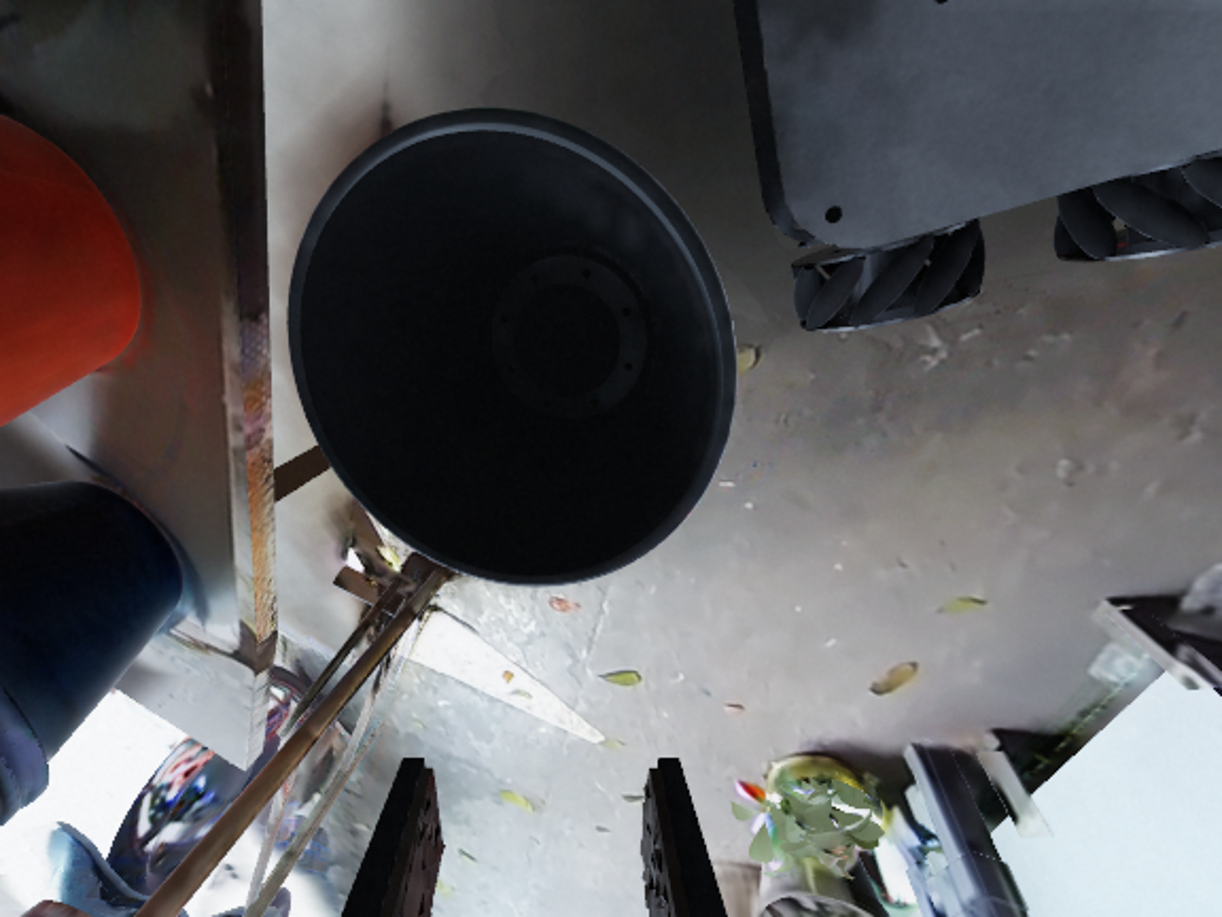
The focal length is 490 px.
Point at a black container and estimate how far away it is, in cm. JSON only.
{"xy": [448, 274], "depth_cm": 41.4}
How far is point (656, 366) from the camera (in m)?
0.437
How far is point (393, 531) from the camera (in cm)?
37.6
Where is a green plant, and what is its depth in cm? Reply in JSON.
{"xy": [836, 803], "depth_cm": 102.4}
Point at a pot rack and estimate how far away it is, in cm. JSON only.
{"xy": [302, 744], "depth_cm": 69.3}
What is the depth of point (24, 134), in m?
0.325
